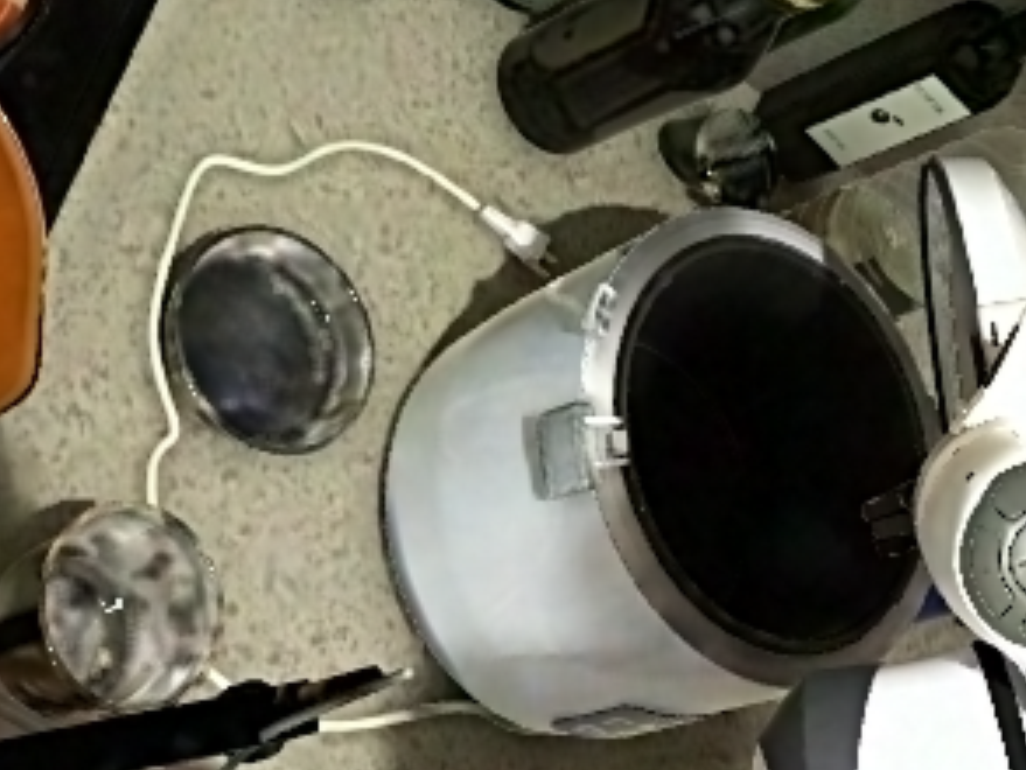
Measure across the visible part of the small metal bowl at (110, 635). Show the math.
Real span ~ 10.4 cm
Opposite edges: (105, 504), (105, 713)
Apparent span = 713 - 504 = 209 px
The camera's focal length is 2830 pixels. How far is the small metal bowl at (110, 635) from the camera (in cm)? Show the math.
Depth = focal length * real span / apparent span = 2830 * 10.4 / 209 = 140.8 cm
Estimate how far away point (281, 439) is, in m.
1.593
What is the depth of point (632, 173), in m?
1.847
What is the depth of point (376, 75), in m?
1.723
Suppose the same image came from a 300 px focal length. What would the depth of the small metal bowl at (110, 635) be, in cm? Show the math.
Depth = focal length * real span / apparent span = 300 * 10.4 / 209 = 14.9 cm
